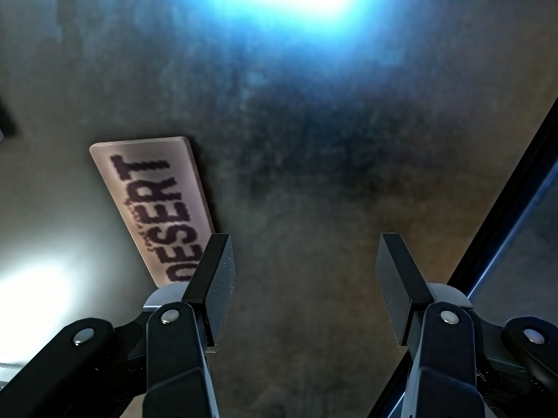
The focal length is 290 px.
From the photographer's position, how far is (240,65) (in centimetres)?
11.5

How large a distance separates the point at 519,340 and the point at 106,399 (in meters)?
0.105

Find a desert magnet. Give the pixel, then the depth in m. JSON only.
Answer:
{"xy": [148, 179], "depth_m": 0.136}

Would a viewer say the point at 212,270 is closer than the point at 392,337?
Yes

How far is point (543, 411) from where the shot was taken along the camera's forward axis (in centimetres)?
7.0

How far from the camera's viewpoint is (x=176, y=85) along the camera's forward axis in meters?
0.120

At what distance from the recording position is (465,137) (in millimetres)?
120

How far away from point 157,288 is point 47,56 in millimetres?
123

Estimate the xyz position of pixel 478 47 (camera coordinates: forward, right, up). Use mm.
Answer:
(103, 75, 60)

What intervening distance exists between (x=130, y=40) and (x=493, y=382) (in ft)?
0.530

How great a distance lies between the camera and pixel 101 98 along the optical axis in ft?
0.413

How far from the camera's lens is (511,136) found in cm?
11.8

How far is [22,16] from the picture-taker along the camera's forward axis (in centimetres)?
11.4

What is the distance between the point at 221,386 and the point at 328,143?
8.03 inches

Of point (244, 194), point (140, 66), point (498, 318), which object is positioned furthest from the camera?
point (498, 318)

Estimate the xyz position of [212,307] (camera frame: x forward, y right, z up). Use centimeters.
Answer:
(9.5, -2.1, -3.1)

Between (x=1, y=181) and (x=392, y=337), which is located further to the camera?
(x=392, y=337)

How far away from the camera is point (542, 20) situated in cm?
9.7
